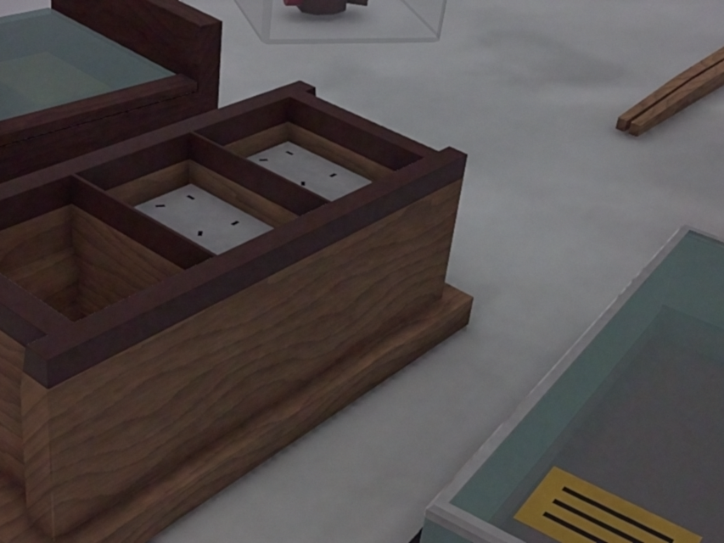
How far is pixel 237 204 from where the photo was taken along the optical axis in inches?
11.69

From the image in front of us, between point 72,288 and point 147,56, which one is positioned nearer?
point 72,288

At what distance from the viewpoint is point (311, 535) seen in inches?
10.34

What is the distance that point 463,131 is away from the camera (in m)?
0.46

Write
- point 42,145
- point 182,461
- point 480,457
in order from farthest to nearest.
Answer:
1. point 42,145
2. point 182,461
3. point 480,457

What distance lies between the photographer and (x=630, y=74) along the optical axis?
0.54 metres

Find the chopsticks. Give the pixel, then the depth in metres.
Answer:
(713, 78), 0.522 metres

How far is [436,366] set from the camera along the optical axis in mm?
324

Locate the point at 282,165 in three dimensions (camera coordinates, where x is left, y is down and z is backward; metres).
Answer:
(0.022, -0.029, -0.315)

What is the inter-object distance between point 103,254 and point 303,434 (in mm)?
67

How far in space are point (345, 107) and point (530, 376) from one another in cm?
18.2

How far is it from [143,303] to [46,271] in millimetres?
55

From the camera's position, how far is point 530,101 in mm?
497

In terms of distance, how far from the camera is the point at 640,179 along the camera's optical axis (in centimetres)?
44.3

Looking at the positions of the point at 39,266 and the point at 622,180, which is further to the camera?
the point at 622,180

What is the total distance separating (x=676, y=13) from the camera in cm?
62.7

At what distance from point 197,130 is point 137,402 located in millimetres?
91

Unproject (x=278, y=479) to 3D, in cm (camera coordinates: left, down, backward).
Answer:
(2.0, 5.0, -27.7)
